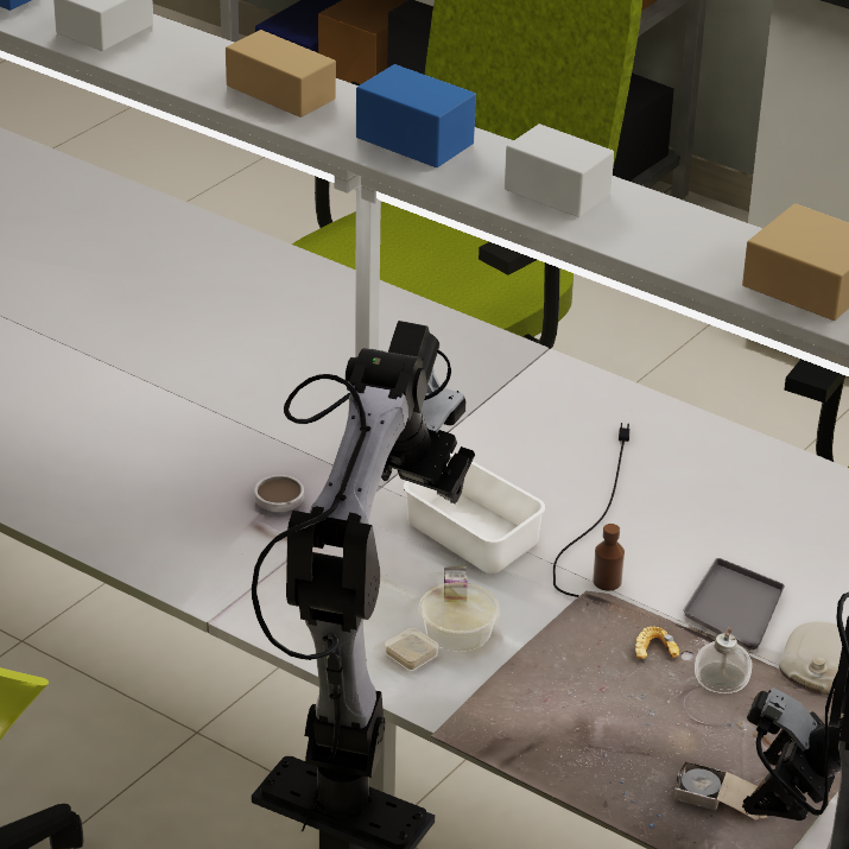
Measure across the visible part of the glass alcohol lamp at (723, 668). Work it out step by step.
Physical size ≈ 7.3 cm
Opposite edges: (694, 664), (751, 672)
Size in pixels = √((751 − 694)² + (672 − 664)²) = 58 px
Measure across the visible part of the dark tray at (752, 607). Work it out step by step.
Physical size ≈ 11.0 cm
Opposite edges: (700, 582), (770, 619)
Size in pixels = √((770 − 700)² + (619 − 582)²) = 79 px
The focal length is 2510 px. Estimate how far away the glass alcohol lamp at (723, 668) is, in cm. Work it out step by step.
Depth = focal length × physical size ÷ size in pixels = 2510 × 7.3 ÷ 58 = 315.9 cm
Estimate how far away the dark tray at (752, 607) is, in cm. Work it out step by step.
Depth = focal length × physical size ÷ size in pixels = 2510 × 11.0 ÷ 79 = 349.5 cm
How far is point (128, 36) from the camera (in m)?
3.48
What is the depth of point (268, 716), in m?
4.33
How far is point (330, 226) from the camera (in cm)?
473.4
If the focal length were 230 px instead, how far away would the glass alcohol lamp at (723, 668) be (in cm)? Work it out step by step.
Depth = focal length × physical size ÷ size in pixels = 230 × 7.3 ÷ 58 = 28.9 cm
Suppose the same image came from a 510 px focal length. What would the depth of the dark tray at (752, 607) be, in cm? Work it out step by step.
Depth = focal length × physical size ÷ size in pixels = 510 × 11.0 ÷ 79 = 71.0 cm
